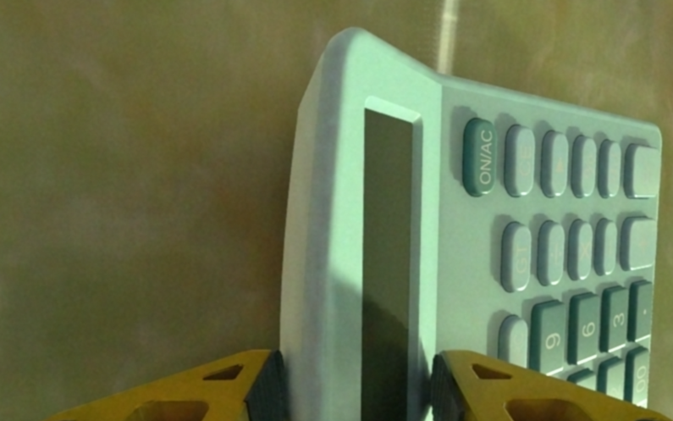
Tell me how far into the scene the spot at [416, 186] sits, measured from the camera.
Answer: 8.9 centimeters
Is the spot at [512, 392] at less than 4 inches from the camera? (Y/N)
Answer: Y
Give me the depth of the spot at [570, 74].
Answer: 16.0 centimeters
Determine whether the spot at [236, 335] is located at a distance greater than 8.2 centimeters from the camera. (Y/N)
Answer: Y
